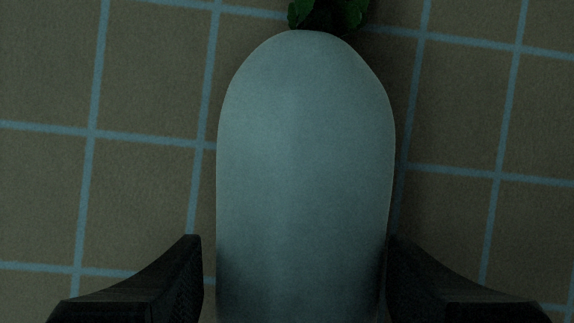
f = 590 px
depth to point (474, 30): 22.7 centimeters
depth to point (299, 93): 17.0 centimeters
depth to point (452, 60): 22.7 centimeters
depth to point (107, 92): 21.3 centimeters
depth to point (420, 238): 23.2 centimeters
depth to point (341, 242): 17.7 centimeters
